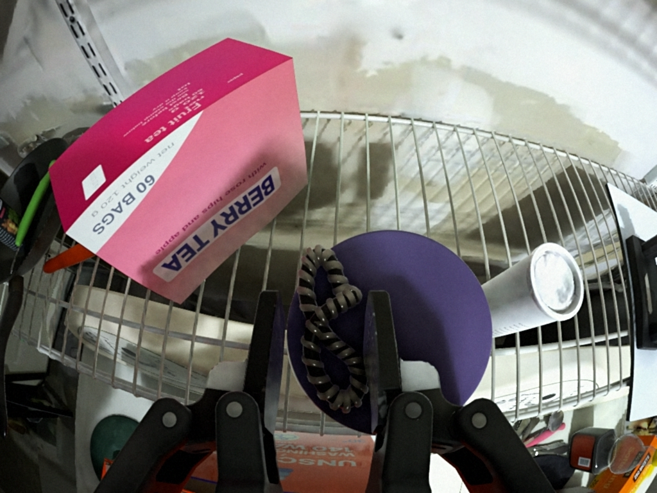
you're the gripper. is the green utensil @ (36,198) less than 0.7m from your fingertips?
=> Yes.
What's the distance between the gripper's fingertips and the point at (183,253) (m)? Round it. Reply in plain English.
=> approx 0.11m
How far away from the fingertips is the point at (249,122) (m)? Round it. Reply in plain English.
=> Distance is 0.10m.
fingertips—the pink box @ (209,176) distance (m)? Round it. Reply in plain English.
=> Around 0.09m, I'd say.
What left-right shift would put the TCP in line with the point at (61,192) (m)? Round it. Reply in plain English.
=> 0.13m to the left to line up with the point at (61,192).
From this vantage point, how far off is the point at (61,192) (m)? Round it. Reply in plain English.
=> The point at (61,192) sits about 0.10m away.
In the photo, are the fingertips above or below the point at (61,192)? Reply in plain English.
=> In the photo, the fingertips are below the point at (61,192).
